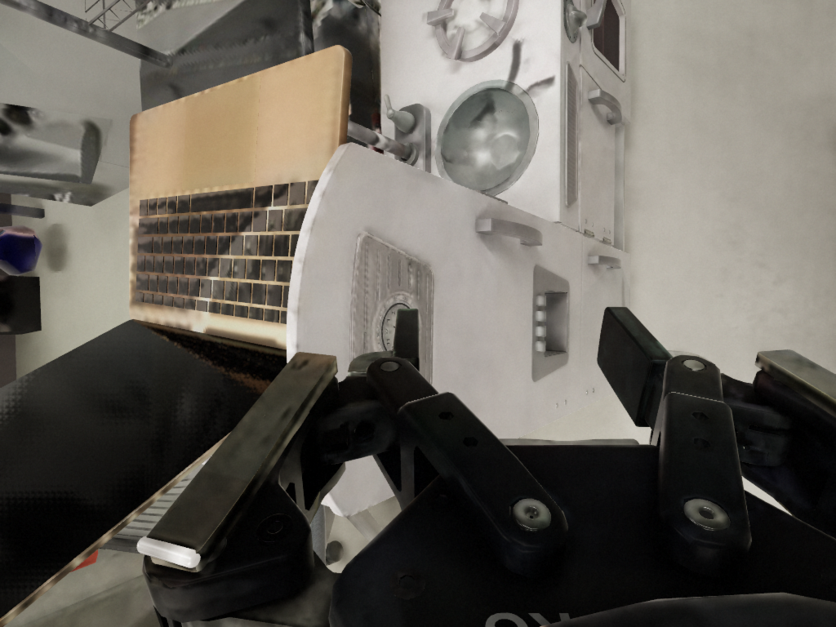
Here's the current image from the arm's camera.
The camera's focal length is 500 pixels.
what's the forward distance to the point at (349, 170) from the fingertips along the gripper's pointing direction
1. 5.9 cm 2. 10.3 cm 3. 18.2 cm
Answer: 3. 18.2 cm
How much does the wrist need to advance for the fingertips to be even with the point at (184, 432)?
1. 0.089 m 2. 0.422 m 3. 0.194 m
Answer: 1. 0.089 m
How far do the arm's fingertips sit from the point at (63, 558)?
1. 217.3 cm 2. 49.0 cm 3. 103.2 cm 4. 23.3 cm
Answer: 4. 23.3 cm
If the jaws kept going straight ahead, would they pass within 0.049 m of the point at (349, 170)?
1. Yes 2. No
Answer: 2. No
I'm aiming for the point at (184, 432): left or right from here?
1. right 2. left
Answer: 2. left
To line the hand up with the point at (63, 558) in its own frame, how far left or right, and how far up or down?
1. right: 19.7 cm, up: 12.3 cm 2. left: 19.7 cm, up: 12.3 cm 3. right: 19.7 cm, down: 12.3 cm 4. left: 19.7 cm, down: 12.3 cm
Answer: 4. left: 19.7 cm, down: 12.3 cm
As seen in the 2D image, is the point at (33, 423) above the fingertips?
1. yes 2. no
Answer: 2. no
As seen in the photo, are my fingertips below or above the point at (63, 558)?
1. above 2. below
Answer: 1. above
